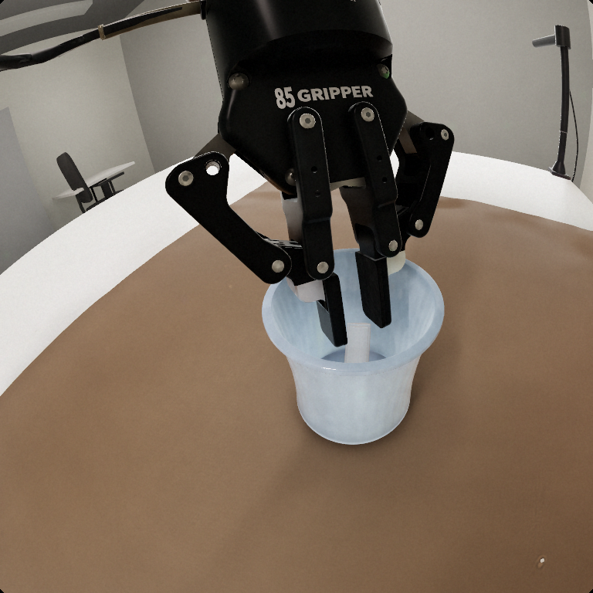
Can you tell how far the spot at column 452, row 442 is from the camera?
15.5 cm
Can you tell how far the spot at column 130, row 236 is from the camera?
53.3 cm
Can you tell how far the spot at column 277, row 55 is from the camera?
7.0 cm
